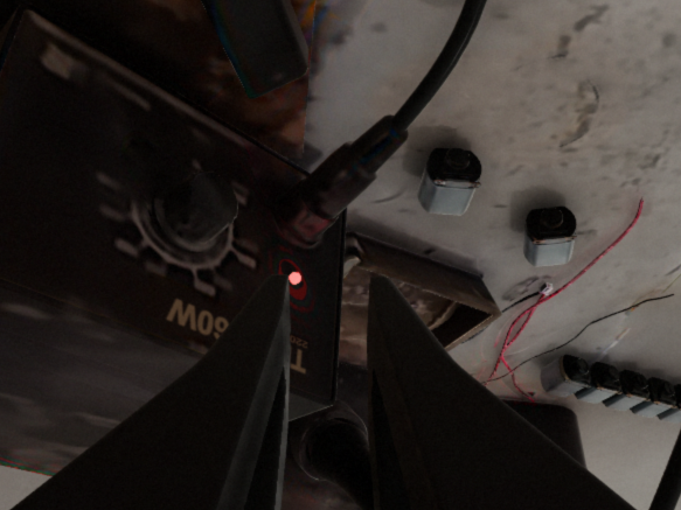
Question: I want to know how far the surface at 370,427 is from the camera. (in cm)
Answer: 11.2

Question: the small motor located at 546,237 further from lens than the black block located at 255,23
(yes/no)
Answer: yes

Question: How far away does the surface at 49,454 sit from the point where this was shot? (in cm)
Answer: 27.0

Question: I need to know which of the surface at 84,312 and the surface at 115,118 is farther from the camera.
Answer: surface at 115,118

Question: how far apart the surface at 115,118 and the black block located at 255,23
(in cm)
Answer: 4.6

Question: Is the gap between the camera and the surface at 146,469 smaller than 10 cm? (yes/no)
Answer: yes

